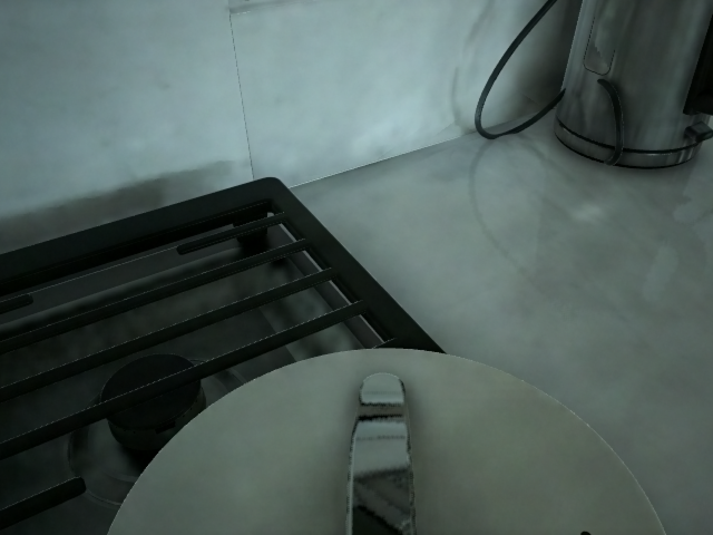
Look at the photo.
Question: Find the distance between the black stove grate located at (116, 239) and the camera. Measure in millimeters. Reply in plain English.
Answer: The distance from the camera to the black stove grate located at (116, 239) is 399mm.

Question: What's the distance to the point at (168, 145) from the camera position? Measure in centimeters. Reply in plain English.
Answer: In camera coordinates, the point at (168, 145) has a depth of 46.2cm.

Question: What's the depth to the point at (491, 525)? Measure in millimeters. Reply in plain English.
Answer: The point at (491, 525) has a depth from the camera of 219mm.

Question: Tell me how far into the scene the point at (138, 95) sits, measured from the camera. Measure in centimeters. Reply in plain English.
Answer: In camera coordinates, the point at (138, 95) has a depth of 43.2cm.

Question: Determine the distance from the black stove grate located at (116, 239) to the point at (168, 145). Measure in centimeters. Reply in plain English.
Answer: The point at (168, 145) lies at a distance from the black stove grate located at (116, 239) of about 9.7cm.

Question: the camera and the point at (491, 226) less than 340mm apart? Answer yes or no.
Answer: no

